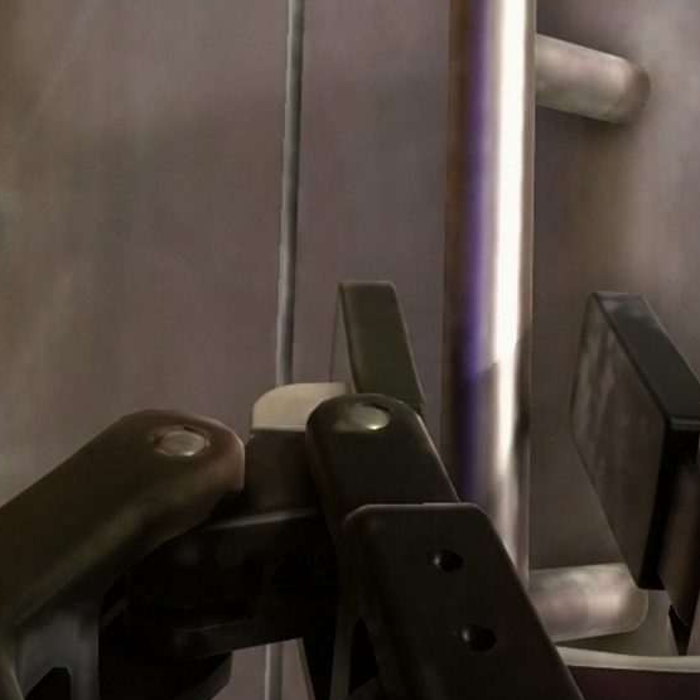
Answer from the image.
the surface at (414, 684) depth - 85 mm
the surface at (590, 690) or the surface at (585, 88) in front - the surface at (590, 690)
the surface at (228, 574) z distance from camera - 122 mm
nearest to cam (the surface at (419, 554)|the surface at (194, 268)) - the surface at (419, 554)
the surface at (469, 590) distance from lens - 95 mm
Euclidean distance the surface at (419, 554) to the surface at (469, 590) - 5 mm
